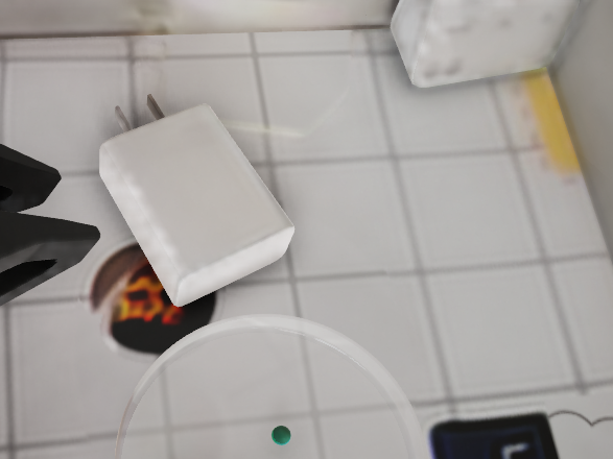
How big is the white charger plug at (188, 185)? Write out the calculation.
True size ≈ 6.1 cm
Edge pixels: (152, 122), (241, 278)
Size in the image = √((241 − 152)² + (278 − 122)²) = 180 px
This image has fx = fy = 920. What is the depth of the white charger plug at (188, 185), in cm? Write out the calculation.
Distance = focal length × true size / size in the image = 920 × 6.1 / 180 = 31.2 cm
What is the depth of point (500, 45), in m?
0.36
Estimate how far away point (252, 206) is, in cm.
30.6
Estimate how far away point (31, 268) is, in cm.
25.5
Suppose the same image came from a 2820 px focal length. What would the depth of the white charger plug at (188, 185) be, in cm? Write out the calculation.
Distance = focal length × true size / size in the image = 2820 × 6.1 / 180 = 95.6 cm
